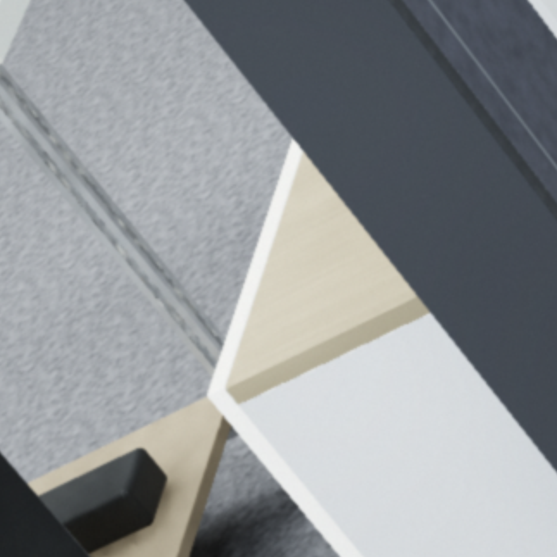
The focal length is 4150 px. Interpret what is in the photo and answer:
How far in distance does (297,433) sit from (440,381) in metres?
0.09

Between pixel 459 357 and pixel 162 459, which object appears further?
pixel 162 459

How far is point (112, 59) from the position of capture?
416.9 cm

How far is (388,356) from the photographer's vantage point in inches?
84.30

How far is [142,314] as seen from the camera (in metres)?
3.62

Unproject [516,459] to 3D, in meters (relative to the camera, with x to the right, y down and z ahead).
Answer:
(0.124, 0.094, 2.165)

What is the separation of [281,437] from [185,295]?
0.95 meters

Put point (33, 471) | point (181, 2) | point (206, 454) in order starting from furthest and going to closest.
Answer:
point (181, 2) > point (33, 471) > point (206, 454)

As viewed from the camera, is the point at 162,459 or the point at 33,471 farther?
the point at 33,471

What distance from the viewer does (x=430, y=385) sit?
84.53 inches

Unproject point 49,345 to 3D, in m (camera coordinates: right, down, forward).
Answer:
(-0.204, 0.060, 3.700)

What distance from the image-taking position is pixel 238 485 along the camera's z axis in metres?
3.25

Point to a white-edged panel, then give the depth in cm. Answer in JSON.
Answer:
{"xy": [268, 461], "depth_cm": 219.9}

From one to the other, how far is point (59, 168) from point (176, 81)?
95.5cm

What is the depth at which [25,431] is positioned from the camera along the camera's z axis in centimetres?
358.6

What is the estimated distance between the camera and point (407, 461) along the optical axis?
2179 millimetres

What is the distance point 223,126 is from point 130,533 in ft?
2.75

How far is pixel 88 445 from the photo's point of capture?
348.1 centimetres
